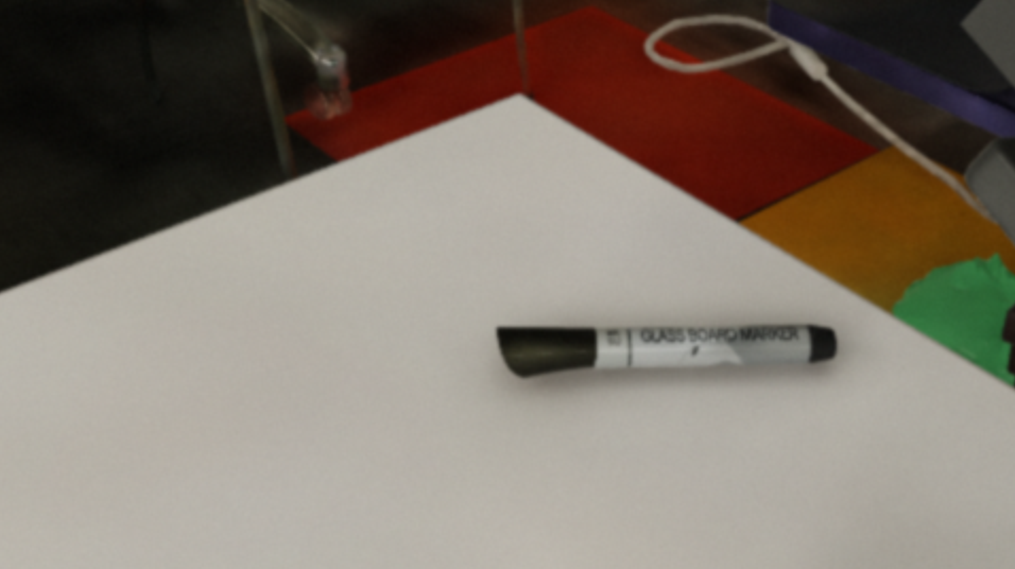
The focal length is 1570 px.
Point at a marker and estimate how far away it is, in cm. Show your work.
Position in the image: (667, 345)
Endpoints: (596, 348), (836, 344)
Apparent size = sqrt((836 - 596)^2 + (348 - 344)^2) = 240 px
True size: about 9.6 cm
Depth = focal length * true size / apparent size = 1570 * 9.6 / 240 = 62.8 cm
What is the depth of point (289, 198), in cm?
75.7
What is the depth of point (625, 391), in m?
0.627
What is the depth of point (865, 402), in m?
0.616
